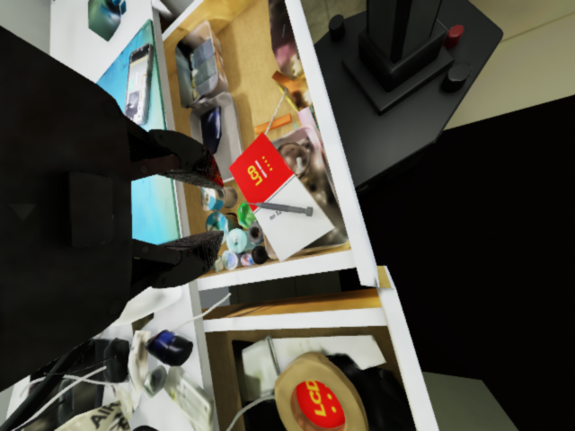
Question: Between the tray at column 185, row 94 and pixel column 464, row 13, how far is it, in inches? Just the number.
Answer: 31.8

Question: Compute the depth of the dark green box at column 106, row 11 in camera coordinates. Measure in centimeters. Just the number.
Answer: 38.6

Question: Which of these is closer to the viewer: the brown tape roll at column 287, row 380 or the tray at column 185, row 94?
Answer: brown tape roll

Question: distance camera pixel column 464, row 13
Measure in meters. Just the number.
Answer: 0.518

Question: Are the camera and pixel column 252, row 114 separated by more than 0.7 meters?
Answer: No.

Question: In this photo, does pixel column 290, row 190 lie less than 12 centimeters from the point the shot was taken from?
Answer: No.

